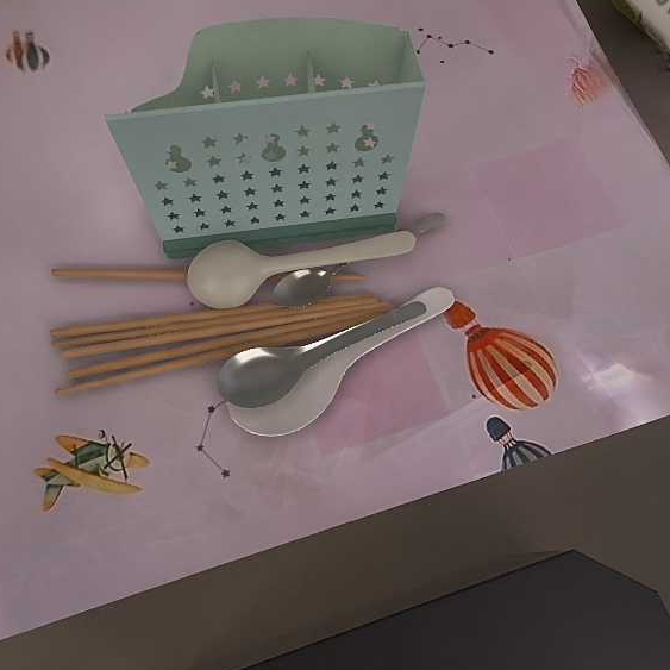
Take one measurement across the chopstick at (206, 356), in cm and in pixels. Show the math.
Physical size ≈ 23.9 cm
Endpoints: (53, 393), (375, 317)
Size in pixels = √((375 − 53)² + (393 − 317)²) = 331 px
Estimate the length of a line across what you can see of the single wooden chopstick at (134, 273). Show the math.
Physical size ≈ 10.7 cm
Endpoints: (51, 272), (187, 274)
Size in pixels = √((187 − 51)² + (274 − 272)²) = 136 px
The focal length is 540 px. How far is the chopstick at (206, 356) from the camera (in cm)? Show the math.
Depth = focal length × physical size ÷ size in pixels = 540 × 23.9 ÷ 331 = 39.0 cm
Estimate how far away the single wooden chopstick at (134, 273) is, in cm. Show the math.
Depth = focal length × physical size ÷ size in pixels = 540 × 10.7 ÷ 136 = 42.5 cm
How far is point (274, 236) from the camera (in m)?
0.43
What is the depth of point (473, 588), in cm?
54.5
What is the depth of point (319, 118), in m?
0.32
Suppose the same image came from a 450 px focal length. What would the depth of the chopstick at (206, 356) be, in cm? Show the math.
Depth = focal length × physical size ÷ size in pixels = 450 × 23.9 ÷ 331 = 32.5 cm
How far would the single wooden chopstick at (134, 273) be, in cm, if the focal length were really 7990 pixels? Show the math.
Depth = focal length × physical size ÷ size in pixels = 7990 × 10.7 ÷ 136 = 628.6 cm
